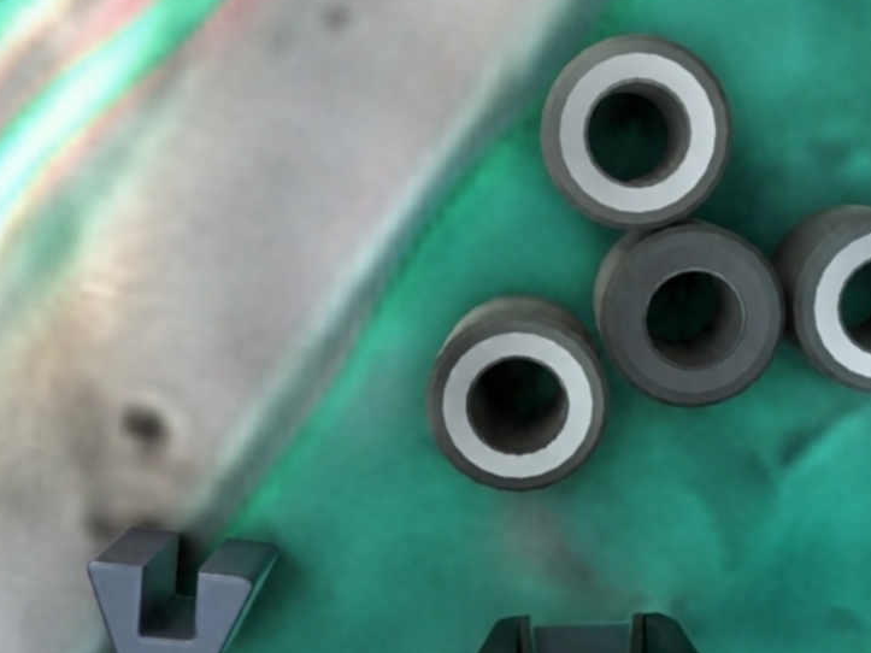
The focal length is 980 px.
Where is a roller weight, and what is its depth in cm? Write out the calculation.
Pixel: (704, 129)
Opposite edges: (579, 211), (693, 53)
Span in the image = sqrt((693 - 579)^2 + (211 - 53)^2) = 195 px
Real span: about 1.9 cm
Depth = focal length * real span / span in the image = 980 * 1.9 / 195 = 9.5 cm
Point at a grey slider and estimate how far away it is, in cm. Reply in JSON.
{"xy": [145, 558], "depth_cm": 10.7}
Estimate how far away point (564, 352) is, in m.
0.098
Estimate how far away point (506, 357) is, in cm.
9.9
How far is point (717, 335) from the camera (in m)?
0.106
